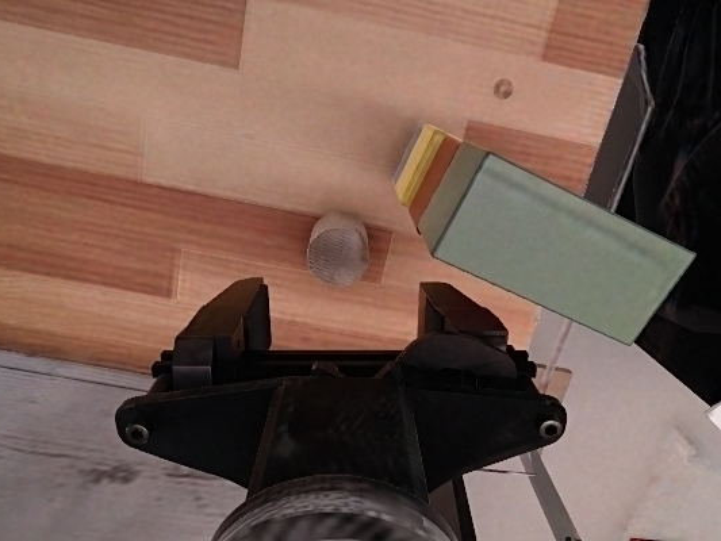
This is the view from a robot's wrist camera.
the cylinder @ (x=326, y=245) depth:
23 cm
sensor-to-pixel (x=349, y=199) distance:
26 cm
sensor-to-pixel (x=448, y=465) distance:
12 cm
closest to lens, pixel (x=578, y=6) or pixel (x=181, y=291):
Pixel (x=578, y=6)
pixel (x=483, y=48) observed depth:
24 cm
